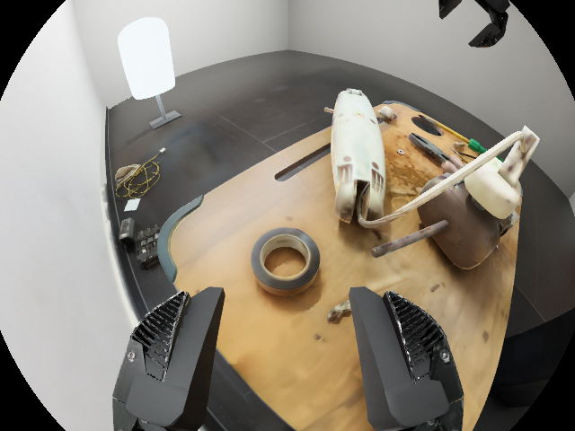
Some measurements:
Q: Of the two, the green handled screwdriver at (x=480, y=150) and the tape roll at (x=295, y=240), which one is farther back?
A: the green handled screwdriver
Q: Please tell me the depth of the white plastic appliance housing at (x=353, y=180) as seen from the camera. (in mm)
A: about 184 mm
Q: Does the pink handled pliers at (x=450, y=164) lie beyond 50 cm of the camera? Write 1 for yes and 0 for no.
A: 0
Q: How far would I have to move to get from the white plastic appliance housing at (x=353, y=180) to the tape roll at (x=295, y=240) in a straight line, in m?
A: about 0.075 m
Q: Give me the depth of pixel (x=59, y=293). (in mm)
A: about 236 mm
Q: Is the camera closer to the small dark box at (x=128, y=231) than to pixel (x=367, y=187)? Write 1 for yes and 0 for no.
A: 0
